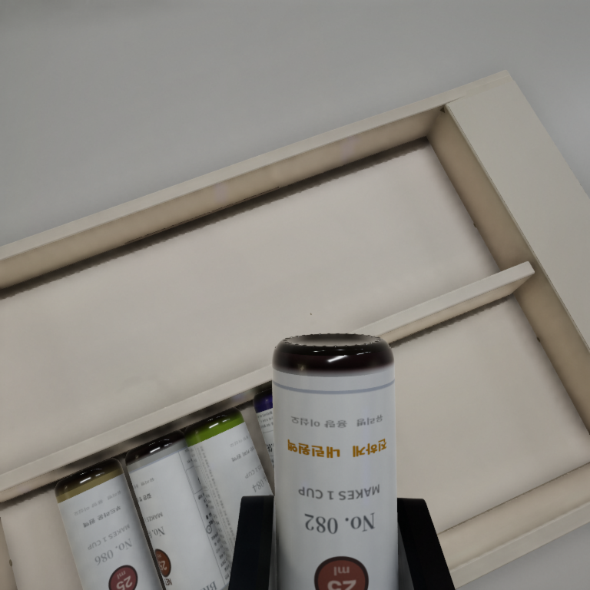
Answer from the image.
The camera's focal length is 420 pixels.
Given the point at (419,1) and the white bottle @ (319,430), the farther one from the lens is the point at (419,1).
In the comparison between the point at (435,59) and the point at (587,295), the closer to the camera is the point at (587,295).
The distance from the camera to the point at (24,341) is 185 mm.
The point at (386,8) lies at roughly 237 mm from the camera.
